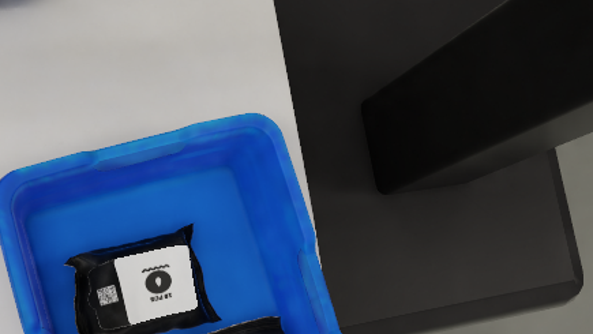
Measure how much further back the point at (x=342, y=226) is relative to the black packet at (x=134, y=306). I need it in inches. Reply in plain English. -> Around 25.9 in, I think.
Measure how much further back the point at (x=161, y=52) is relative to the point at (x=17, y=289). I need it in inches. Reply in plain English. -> Around 6.2 in, I think.
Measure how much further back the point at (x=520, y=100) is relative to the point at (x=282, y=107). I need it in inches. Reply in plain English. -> Around 6.9 in, I think.
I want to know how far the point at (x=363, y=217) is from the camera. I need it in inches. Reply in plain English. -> That's 58.7 in.
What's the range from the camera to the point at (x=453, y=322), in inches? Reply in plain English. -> The camera is 59.6 in from the point at (x=453, y=322).
